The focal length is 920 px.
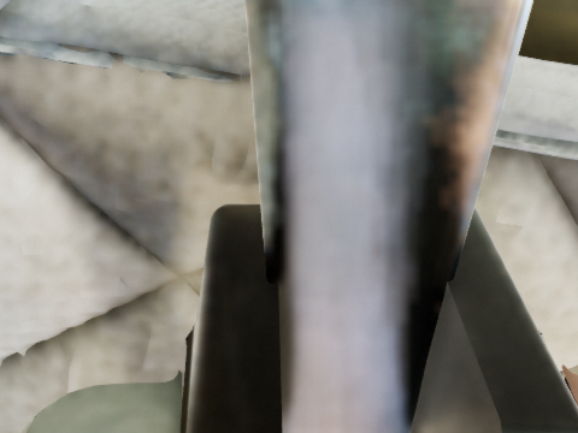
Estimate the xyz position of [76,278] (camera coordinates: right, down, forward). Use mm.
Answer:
(-28, 8, 122)

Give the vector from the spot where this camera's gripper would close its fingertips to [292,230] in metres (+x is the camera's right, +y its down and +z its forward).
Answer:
(-0.005, -0.006, -0.025)

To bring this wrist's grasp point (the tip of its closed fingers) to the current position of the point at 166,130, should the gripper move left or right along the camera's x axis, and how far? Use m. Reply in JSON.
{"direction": "left", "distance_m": 0.020}

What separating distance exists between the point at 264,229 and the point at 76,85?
4.0 cm

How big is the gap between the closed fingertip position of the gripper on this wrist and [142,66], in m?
0.033

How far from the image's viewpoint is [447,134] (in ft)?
0.215

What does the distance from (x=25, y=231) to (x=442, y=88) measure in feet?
0.224

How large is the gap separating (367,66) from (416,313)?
0.027 metres

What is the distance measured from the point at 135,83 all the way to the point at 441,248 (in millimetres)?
45

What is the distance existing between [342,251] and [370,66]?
0.059ft

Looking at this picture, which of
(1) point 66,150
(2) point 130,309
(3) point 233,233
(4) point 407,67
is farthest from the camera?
(2) point 130,309

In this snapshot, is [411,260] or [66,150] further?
[66,150]

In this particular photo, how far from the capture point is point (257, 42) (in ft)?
0.197

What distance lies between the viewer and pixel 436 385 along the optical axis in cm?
8.1

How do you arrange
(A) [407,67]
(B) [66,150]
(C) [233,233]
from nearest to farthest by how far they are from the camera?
1. (A) [407,67]
2. (C) [233,233]
3. (B) [66,150]

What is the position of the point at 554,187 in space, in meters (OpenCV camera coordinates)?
(0.033, -0.004, 0.115)

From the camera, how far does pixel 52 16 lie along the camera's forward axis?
0.097 m

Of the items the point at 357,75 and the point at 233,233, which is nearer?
the point at 357,75

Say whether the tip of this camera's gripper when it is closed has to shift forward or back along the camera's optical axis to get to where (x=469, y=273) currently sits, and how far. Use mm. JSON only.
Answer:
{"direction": "back", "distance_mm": 18}

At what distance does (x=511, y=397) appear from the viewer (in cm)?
6.3

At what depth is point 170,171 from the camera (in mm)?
109

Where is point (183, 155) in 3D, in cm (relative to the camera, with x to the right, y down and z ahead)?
(-1.2, -0.7, 10.7)

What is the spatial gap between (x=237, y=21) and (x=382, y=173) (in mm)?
38

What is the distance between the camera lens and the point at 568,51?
4.67 inches

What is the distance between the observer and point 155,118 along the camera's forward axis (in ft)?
0.342

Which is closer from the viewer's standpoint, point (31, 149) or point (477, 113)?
point (477, 113)

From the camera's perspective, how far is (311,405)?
0.089 m
